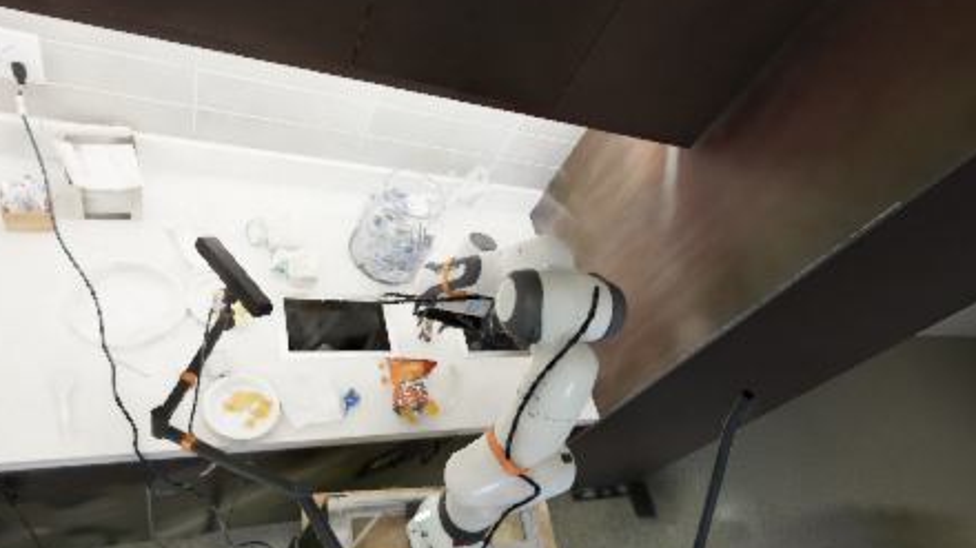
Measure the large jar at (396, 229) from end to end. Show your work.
Physical size ≈ 30.4 cm
Edges: (372, 279), (425, 173)
Size in pixels = √((425 − 372)² + (279 − 173)²) = 119 px
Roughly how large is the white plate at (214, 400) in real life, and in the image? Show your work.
Physical size ≈ 14.9 cm
Edges: (240, 373), (240, 439)
Size in pixels = 439 − 373 = 66 px
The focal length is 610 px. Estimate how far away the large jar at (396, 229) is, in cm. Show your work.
Depth = focal length × physical size / size in pixels = 610 × 30.4 / 119 = 155.8 cm
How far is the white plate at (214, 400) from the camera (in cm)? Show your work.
Depth = focal length × physical size / size in pixels = 610 × 14.9 / 66 = 137.7 cm
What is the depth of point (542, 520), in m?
1.541
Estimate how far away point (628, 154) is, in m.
1.608
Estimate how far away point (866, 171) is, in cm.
107.7
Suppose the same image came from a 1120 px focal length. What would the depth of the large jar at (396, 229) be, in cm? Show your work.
Depth = focal length × physical size / size in pixels = 1120 × 30.4 / 119 = 286.1 cm
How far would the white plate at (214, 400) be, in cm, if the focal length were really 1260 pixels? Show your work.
Depth = focal length × physical size / size in pixels = 1260 × 14.9 / 66 = 284.5 cm
